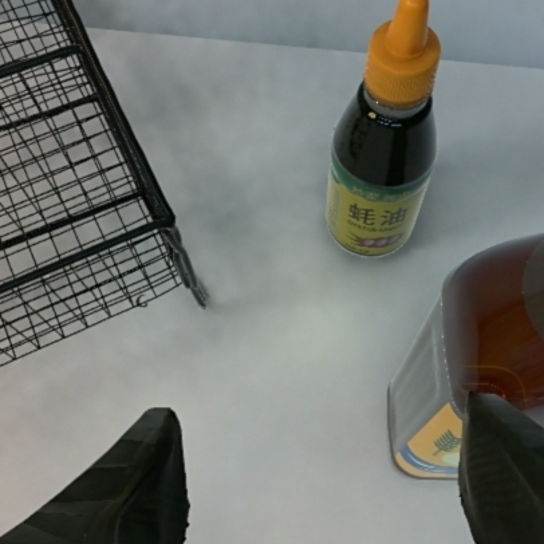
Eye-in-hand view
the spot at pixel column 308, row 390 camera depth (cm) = 37.4
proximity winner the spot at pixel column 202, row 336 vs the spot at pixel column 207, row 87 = spot at pixel column 202, row 336
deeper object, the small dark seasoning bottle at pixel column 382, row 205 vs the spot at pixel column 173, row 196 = spot at pixel column 173, row 196
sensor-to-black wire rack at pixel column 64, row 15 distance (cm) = 34.8
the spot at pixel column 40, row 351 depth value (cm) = 39.0
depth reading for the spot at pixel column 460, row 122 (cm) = 44.3
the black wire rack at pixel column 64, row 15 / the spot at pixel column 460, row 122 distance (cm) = 25.3
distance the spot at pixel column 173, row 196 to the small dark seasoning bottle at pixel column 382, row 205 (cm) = 14.9
